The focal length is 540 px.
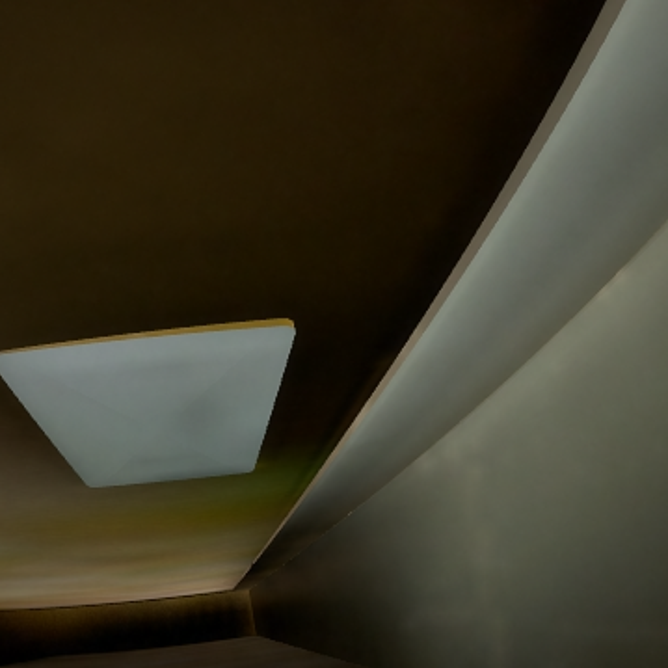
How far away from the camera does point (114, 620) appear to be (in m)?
1.042

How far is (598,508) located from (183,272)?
12.2 centimetres

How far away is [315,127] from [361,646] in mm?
368

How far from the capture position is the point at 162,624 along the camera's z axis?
3.496 ft

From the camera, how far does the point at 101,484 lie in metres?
0.199

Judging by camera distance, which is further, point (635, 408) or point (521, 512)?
point (521, 512)

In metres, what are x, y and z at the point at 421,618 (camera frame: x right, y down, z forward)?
(0.049, 0.141, 0.246)

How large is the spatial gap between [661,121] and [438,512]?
0.189 metres

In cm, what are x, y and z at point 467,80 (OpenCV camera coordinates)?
(2.1, -3.7, 7.3)

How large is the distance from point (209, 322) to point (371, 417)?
8.7cm

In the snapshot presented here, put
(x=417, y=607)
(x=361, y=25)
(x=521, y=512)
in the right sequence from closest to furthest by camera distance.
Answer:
(x=361, y=25)
(x=521, y=512)
(x=417, y=607)

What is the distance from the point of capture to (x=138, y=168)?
73mm

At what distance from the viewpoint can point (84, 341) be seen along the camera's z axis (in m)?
0.107

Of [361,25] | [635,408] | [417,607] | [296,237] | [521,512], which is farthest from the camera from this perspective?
[417,607]

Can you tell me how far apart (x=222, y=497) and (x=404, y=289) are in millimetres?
183

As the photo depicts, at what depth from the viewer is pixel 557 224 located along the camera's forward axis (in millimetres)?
104

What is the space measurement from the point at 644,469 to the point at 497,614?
0.316 ft

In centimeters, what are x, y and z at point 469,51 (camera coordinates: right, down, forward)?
(2.0, -3.9, 6.8)

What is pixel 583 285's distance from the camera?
129mm

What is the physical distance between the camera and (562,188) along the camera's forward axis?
0.308ft

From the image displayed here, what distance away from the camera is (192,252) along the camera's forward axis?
9.3 cm
